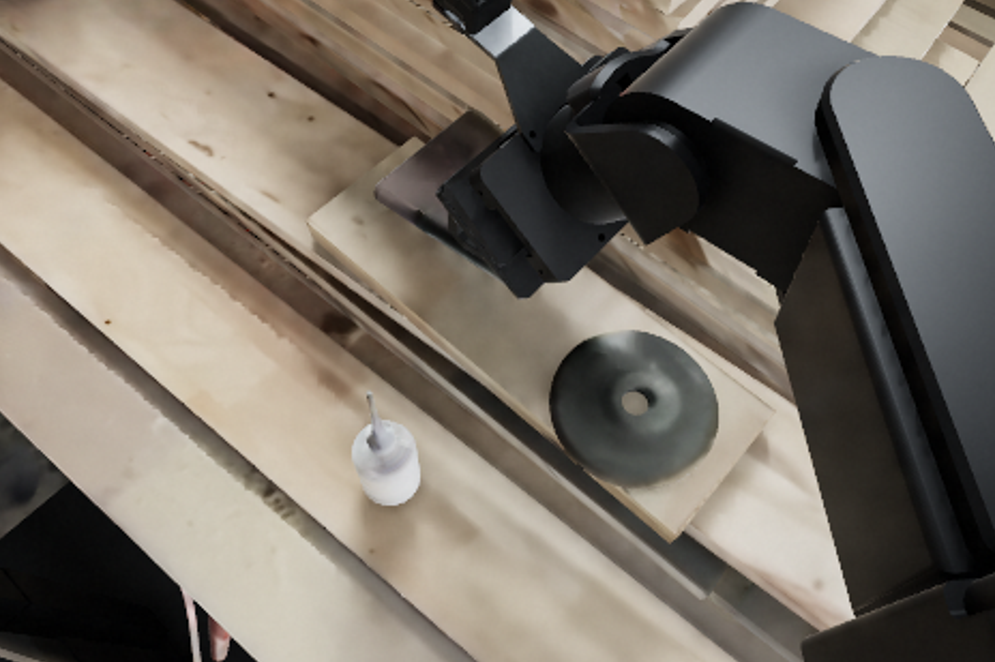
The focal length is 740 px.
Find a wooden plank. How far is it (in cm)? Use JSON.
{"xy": [423, 281], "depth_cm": 48.5}
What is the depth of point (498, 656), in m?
0.472
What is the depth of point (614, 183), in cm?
27.6
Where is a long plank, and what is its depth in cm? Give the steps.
Location: (299, 382)
Edges: (347, 548), (448, 432)
Span in pixels = √((448 - 347)² + (548 - 432)²) = 154 px
Physical span ≈ 10.4 cm
Depth = focal length · physical span / span in pixels = 740 · 10.4 / 154 = 50.0 cm
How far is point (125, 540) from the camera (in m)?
1.067
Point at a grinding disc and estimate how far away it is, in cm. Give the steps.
Location: (665, 369)
Edges: (548, 409), (718, 409)
Span in pixels = 718 - 548 = 170 px
Physical span ≈ 10.3 cm
Depth = focal length · physical span / span in pixels = 740 · 10.3 / 170 = 44.8 cm
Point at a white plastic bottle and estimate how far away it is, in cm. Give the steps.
Location: (391, 470)
Edges: (351, 458), (413, 437)
Span in pixels = √((413 - 351)² + (458 - 437)²) = 65 px
Physical span ≈ 3.9 cm
Depth = focal length · physical span / span in pixels = 740 · 3.9 / 65 = 44.4 cm
